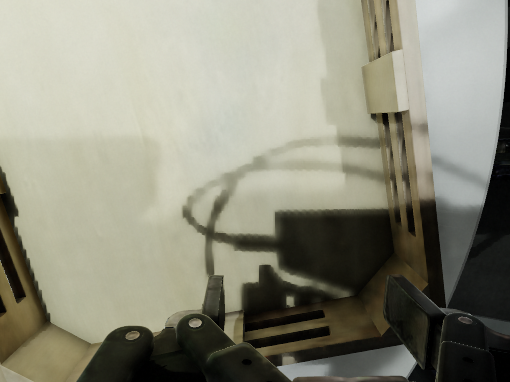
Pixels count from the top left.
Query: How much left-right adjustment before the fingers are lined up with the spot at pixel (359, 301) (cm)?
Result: Right by 5.6 centimetres.
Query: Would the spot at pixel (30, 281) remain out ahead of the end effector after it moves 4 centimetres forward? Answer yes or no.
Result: Yes.
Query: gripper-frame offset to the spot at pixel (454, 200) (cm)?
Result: Right by 12.1 centimetres, up by 2.4 centimetres, forward by 8.3 centimetres.
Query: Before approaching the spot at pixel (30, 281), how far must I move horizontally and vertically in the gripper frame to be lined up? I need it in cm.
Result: Left by 18.5 centimetres, down by 3.8 centimetres.
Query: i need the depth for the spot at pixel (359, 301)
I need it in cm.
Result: Around 24.9 centimetres.
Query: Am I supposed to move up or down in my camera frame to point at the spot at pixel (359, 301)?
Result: Down.
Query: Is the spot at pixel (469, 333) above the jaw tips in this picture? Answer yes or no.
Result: No.
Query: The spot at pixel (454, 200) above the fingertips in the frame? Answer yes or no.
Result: Yes.
